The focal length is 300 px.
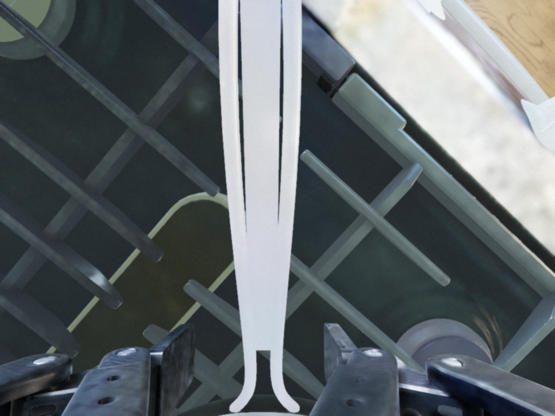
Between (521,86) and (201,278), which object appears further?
(521,86)

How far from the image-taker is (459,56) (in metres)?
0.20

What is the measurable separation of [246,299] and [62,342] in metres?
0.16

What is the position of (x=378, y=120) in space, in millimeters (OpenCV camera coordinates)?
(66, -57, 195)

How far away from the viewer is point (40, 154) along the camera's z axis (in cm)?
18.4

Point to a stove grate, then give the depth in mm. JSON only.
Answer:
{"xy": [421, 164], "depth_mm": 198}

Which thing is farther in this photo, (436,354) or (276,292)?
(436,354)

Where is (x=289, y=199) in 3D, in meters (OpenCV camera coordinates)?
(0.004, -0.003, 0.104)

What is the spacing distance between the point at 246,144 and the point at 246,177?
0.039 ft

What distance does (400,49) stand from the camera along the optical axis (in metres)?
0.20

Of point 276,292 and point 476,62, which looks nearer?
point 276,292

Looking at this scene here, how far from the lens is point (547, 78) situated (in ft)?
3.62

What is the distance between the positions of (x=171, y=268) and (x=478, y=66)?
0.850 ft

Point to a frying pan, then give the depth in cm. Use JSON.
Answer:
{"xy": [260, 317], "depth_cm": 12.9}

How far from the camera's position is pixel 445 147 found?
20.4 cm

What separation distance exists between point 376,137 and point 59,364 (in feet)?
0.66

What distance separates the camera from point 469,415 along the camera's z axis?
6.7cm

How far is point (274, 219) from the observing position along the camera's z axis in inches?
4.37

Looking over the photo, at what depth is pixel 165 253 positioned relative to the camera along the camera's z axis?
8.67 inches
